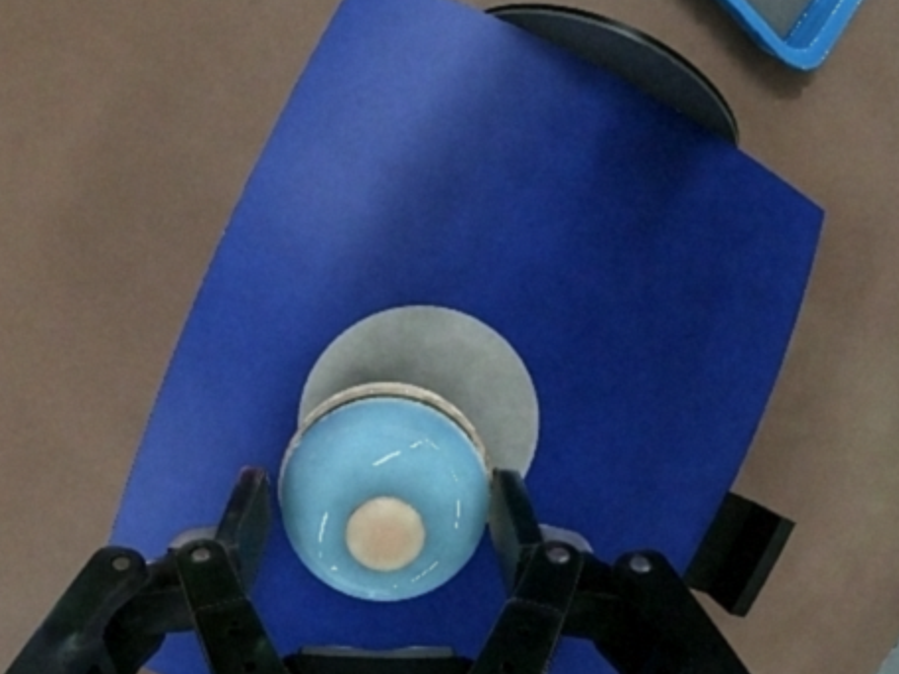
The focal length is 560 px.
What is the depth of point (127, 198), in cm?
31.4
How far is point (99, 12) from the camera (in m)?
0.312
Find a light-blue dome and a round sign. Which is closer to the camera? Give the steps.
Light-blue dome: pixel (387, 519), depth ≈ 12.6 cm
Round sign: pixel (655, 79), depth ≈ 17.7 cm
Comparison: 12.6 < 17.7
Closer to the camera: light-blue dome
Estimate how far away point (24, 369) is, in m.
0.315
